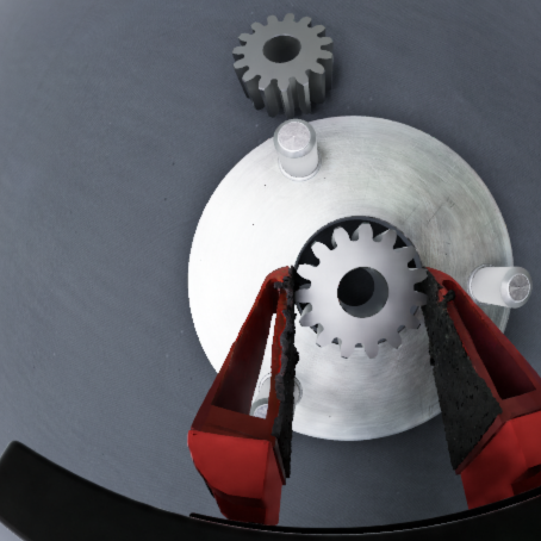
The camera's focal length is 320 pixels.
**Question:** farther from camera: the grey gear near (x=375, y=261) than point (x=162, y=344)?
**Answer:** nope

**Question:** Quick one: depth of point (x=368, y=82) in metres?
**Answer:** 0.123

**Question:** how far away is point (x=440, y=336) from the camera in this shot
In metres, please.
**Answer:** 0.075

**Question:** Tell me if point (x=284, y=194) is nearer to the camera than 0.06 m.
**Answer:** nope

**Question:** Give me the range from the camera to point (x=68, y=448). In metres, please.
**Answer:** 0.155

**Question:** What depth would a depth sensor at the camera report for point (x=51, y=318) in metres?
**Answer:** 0.153

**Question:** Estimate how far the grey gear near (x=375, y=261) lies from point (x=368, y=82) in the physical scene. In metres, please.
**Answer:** 0.090

